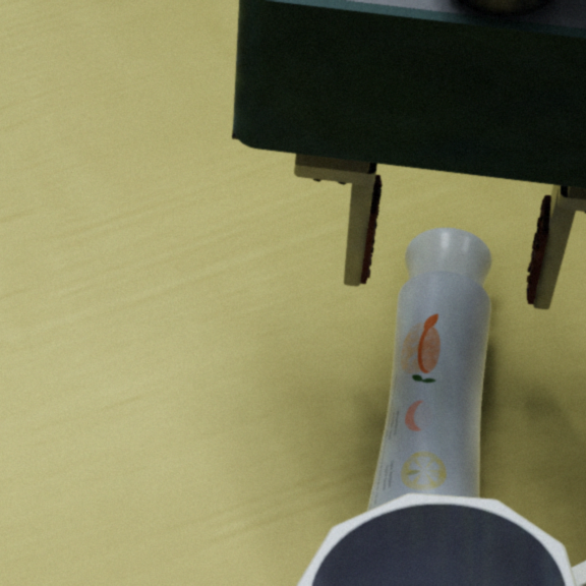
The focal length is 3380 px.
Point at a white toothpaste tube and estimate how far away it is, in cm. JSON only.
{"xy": [425, 460], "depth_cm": 111.7}
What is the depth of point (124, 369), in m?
1.202
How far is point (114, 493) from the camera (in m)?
1.163
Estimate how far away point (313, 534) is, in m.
1.144
